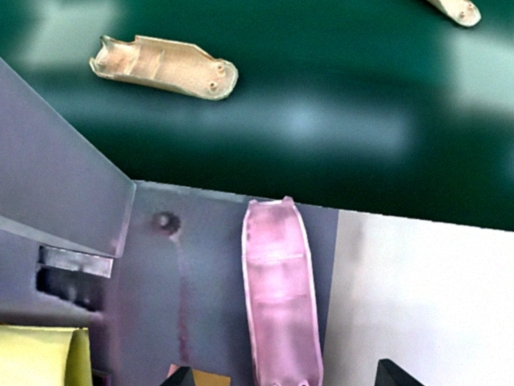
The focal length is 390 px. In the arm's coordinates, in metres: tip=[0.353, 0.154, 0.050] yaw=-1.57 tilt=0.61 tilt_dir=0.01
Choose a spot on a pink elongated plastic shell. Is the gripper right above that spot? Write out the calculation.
Pink elongated plastic shell: at (283, 300)
Where the gripper would land: (284, 354)
Gap right in the image: about 0.000 m
Gap up in the image: about 0.024 m
Image right, in the arm's axes = (cos(yaw), sin(yaw)) = (cos(-1.57), sin(-1.57)) = (0.001, -1.000)
Image up, in the arm's axes = (-sin(yaw), cos(yaw)) = (1.000, 0.001)
Move = gap right * image right + gap up * image up = 0.000 * (0.001, -1.000) + 0.024 * (1.000, 0.001) = (0.024, 0.000) m
New position = tip + move = (0.353, 0.154) + (0.024, 0.000) = (0.377, 0.154) m
Distance to move = sqrt(0.024^2 + 0.000^2) = 0.024 m
Lined up (within 0.02 m)? 0.024 >= 0.02, so no
